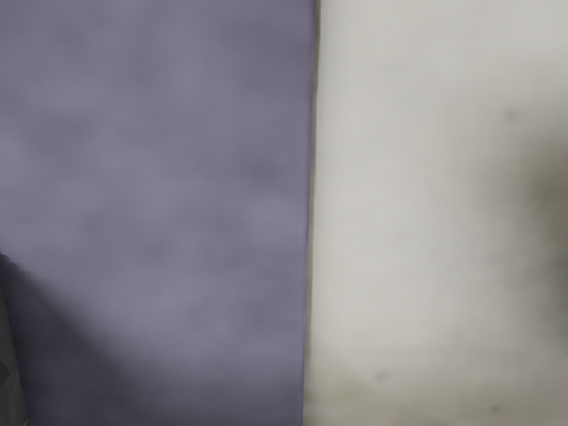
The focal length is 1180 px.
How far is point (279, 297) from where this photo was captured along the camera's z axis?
0.110m

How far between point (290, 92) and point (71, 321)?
3.4cm

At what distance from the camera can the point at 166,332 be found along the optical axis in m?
0.113

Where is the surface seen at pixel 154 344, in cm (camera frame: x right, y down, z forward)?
(-1.3, 1.3, 11.5)

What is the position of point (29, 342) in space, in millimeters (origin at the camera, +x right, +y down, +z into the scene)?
(-25, 13, 114)

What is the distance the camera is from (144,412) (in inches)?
4.79

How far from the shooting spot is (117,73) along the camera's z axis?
92mm

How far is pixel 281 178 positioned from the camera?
100 mm

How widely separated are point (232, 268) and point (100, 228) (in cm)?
1.3

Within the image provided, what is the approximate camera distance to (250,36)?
0.090m

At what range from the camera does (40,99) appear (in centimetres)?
9.4

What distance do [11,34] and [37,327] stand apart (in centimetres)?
3.4

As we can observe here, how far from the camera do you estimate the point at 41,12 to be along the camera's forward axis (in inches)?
3.47

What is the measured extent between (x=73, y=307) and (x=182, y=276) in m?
0.011

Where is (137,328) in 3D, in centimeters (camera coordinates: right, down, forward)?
(-1.4, 1.1, 11.3)

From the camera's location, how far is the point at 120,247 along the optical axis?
106 mm
